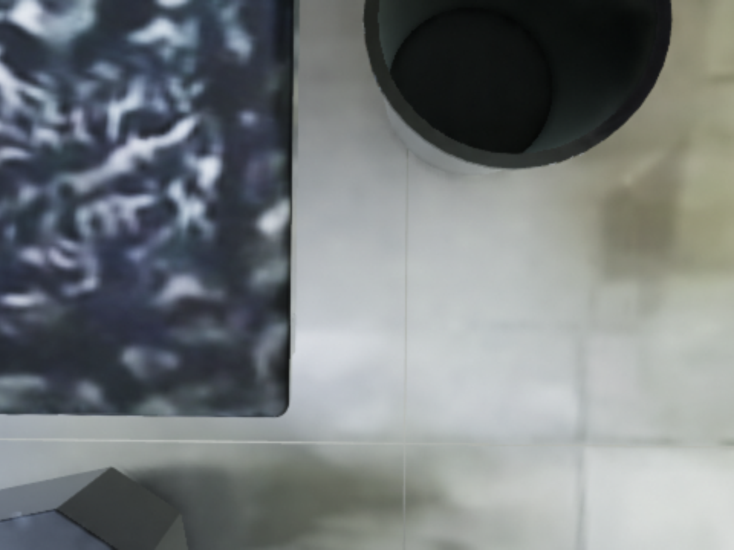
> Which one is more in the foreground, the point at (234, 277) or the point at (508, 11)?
The point at (234, 277)
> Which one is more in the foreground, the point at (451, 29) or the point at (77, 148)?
The point at (77, 148)
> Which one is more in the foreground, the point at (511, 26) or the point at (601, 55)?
The point at (601, 55)
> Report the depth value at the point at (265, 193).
254 millimeters
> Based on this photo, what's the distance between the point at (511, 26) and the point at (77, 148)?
896 millimeters
